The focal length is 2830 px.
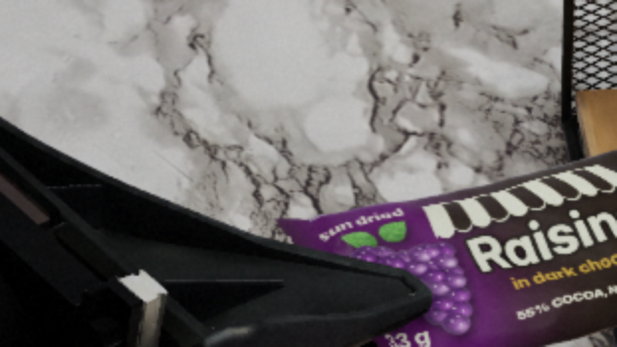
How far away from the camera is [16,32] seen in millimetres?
1035

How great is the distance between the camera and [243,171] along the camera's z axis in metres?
0.960

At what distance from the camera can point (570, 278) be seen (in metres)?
0.700

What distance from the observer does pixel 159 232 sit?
0.678 meters

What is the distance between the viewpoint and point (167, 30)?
1.031 m

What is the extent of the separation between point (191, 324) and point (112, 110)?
0.372 metres

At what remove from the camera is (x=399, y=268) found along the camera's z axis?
689 millimetres

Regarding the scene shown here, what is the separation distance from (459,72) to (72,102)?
137mm

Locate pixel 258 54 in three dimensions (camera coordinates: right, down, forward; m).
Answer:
(-0.018, -0.043, 1.015)

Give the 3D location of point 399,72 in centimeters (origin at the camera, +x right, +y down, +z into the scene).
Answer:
(3.2, -3.6, 100.2)

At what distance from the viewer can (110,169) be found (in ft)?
3.165

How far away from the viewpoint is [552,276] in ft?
2.296

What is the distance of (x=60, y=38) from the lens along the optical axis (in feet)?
3.380

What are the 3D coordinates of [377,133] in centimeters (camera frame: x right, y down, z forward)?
(2.4, -1.4, 97.3)
